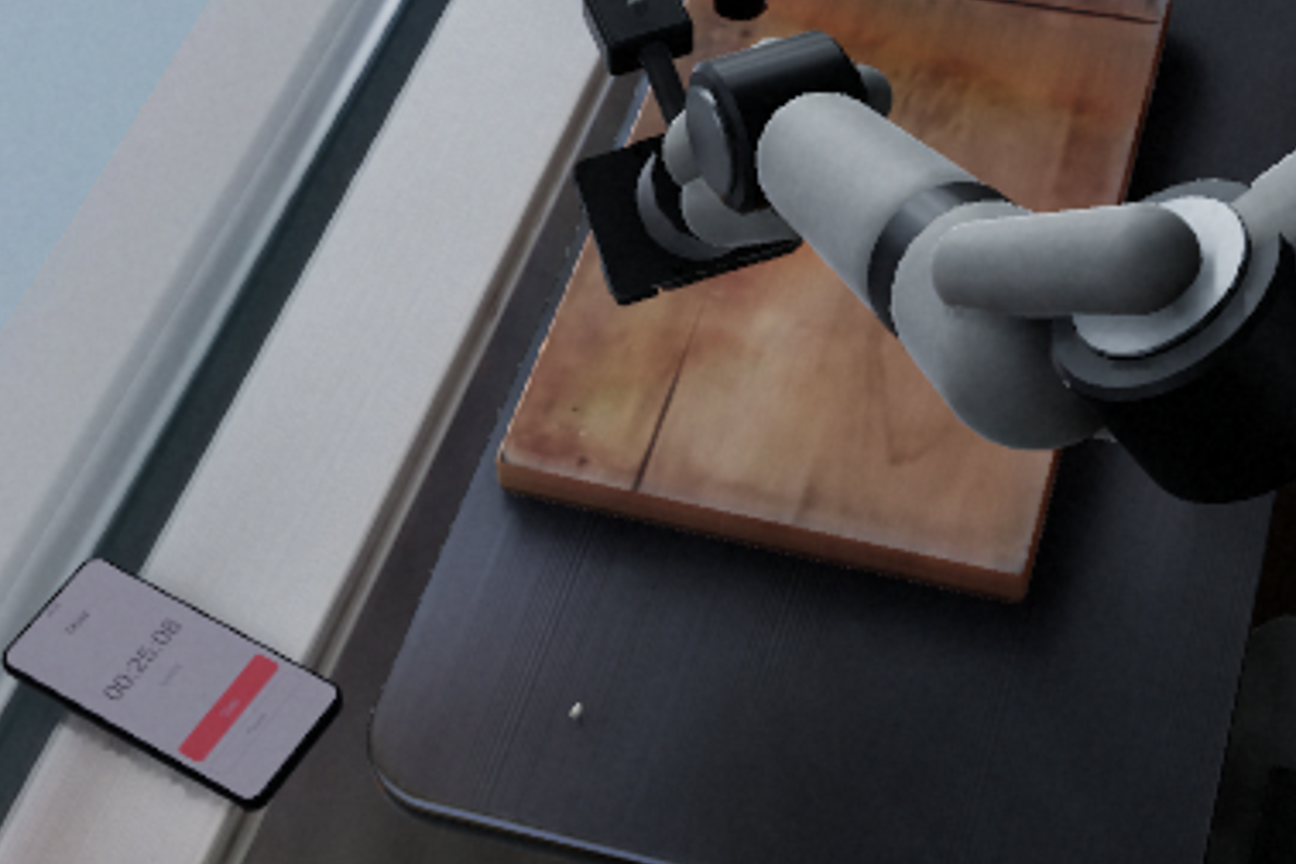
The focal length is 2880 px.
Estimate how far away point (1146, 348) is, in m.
0.886
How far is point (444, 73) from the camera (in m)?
1.625
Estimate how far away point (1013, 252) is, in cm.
92.8
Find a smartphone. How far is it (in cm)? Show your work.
Location: (108, 653)
Opposite edges: (134, 747), (208, 616)
Apparent size = sqrt((208 - 134)^2 + (747 - 616)^2) = 150 px
Physical size: about 7.3 cm
Distance from the camera = focal length * physical size / apparent size = 2880 * 7.3 / 150 = 140.2 cm
